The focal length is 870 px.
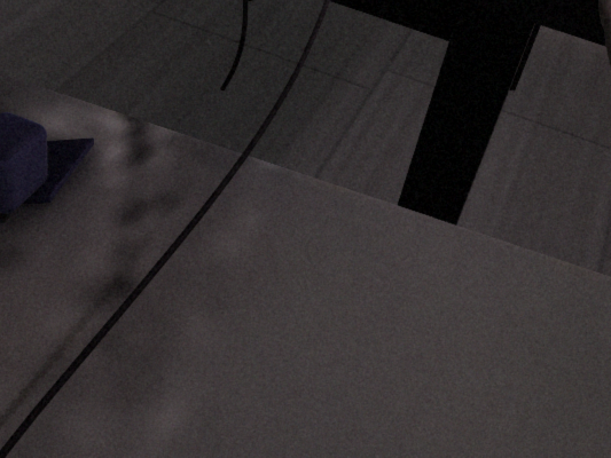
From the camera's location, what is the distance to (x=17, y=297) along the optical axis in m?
0.323

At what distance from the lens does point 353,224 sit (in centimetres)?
38.3

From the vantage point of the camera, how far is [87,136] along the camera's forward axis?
39.7 centimetres

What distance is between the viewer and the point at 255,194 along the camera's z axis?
1.271 feet

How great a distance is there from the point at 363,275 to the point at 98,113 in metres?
0.152

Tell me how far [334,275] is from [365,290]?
0.014 m

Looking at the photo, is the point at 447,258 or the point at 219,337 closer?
the point at 219,337

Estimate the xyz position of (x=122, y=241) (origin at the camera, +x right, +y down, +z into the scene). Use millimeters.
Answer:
(-75, 5, 353)

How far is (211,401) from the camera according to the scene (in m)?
0.303

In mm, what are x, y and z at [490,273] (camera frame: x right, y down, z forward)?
(79, 19, 375)

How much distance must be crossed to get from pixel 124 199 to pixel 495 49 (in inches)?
12.75

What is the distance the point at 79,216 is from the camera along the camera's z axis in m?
0.359

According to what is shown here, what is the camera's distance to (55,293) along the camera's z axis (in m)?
0.327

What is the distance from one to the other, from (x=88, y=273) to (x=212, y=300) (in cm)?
5.0

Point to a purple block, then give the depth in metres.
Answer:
(14,166), 0.331 metres

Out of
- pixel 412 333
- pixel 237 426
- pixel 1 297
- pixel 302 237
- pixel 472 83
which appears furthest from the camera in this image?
pixel 472 83

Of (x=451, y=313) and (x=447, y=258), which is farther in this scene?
(x=447, y=258)

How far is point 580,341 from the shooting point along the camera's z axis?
1.162 feet
